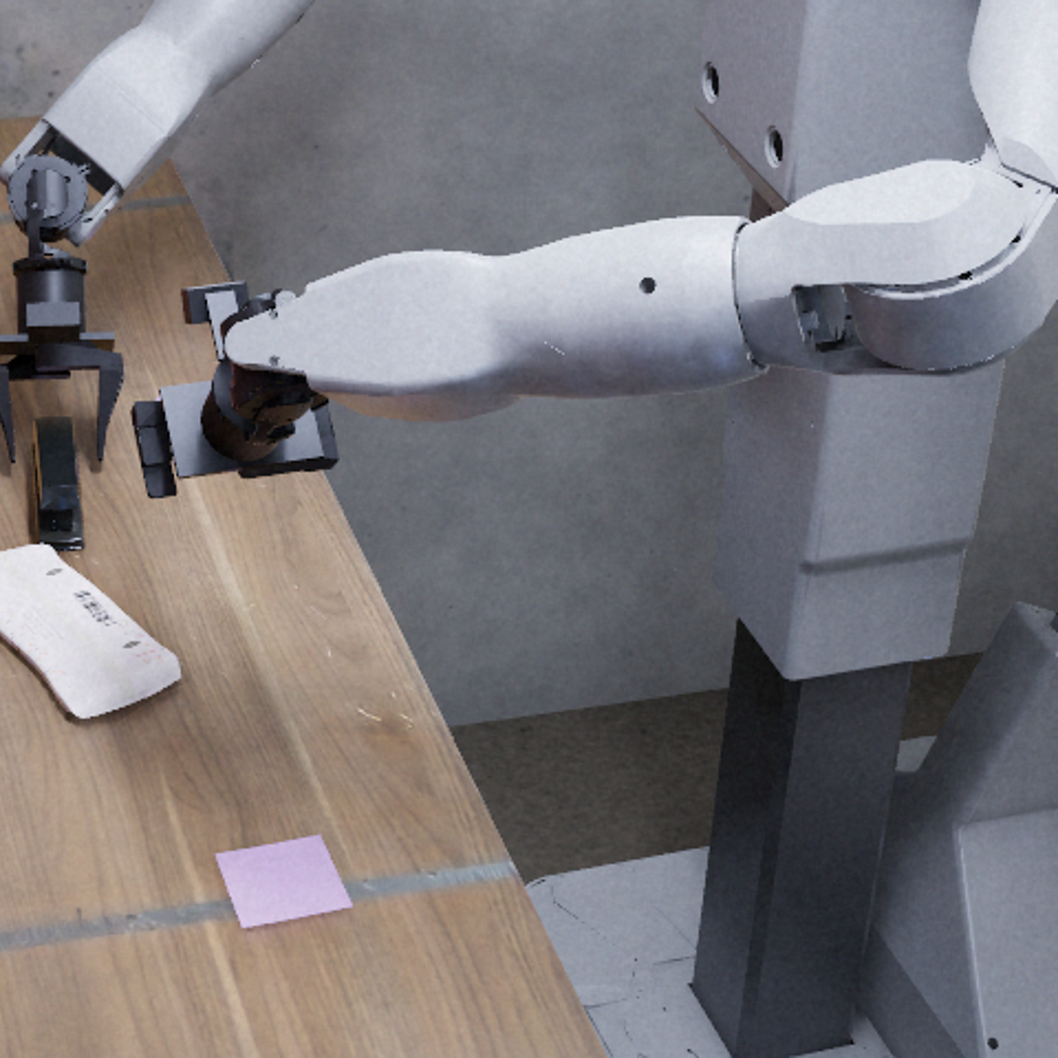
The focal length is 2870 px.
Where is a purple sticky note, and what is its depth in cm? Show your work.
Position in the image: (267, 893)
Opposite edges: (229, 891), (334, 870)
Size in pixels = √((334 − 229)² + (891 − 870)²) = 107 px
Actual size ≈ 7.5 cm
Depth = focal length × actual size / size in pixels = 2870 × 7.5 / 107 = 201.2 cm
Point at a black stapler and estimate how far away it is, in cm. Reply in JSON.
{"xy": [54, 450], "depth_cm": 231.3}
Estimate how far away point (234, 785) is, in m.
2.045
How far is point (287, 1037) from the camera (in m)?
1.830
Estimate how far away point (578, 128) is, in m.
3.151
